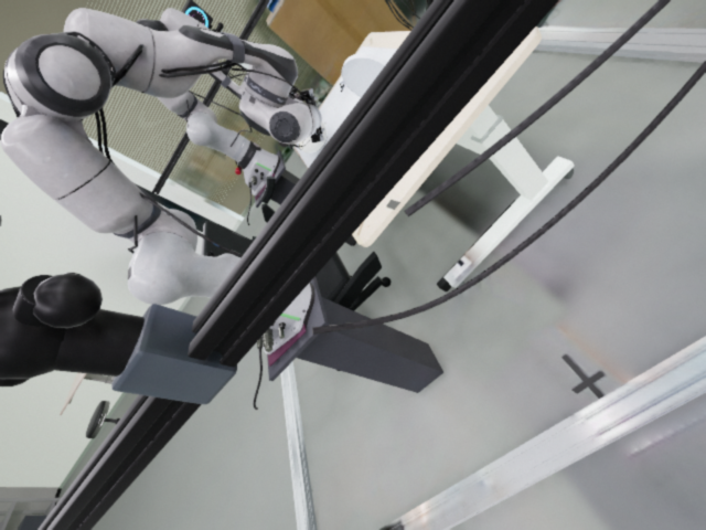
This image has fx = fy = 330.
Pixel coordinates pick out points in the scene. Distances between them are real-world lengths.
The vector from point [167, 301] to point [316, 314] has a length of 327mm.
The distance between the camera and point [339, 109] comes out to 1301mm.
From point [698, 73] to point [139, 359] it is 463mm.
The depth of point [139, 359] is 238mm.
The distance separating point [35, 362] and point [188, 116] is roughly 1384mm.
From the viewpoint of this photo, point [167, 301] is 635mm away.
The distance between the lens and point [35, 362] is 212mm.
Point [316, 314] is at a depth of 820mm.
